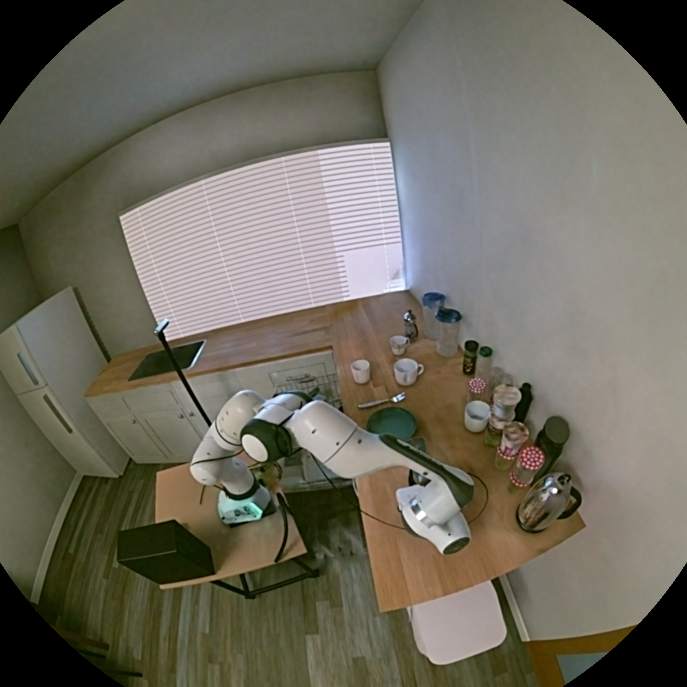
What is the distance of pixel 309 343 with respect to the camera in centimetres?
166.7

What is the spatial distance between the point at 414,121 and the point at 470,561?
6.179 ft

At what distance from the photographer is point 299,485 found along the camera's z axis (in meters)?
1.53

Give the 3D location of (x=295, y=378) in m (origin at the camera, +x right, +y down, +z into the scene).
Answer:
(-0.286, 0.206, 1.646)

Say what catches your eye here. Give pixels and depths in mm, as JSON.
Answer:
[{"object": "silver kettle", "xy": [549, 494], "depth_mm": 488}, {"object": "white cup", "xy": [473, 417], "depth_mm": 982}, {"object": "clear pitcher", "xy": [446, 347], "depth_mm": 1308}]

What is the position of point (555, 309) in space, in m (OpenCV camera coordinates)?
(0.606, -0.096, 0.638)

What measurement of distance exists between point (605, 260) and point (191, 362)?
96.37 inches

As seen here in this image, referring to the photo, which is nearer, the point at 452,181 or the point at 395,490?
the point at 395,490

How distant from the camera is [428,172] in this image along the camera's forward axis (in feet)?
4.03

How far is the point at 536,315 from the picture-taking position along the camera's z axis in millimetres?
735

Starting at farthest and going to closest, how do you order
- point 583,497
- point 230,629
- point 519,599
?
point 230,629
point 519,599
point 583,497

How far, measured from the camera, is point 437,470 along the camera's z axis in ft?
1.66

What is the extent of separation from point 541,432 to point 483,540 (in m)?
0.35

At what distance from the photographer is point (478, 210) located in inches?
35.80

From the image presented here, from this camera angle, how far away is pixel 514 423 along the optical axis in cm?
72.4

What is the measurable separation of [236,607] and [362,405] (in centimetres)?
147.8

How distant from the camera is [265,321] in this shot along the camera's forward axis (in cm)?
204.4

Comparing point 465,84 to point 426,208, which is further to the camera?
point 426,208
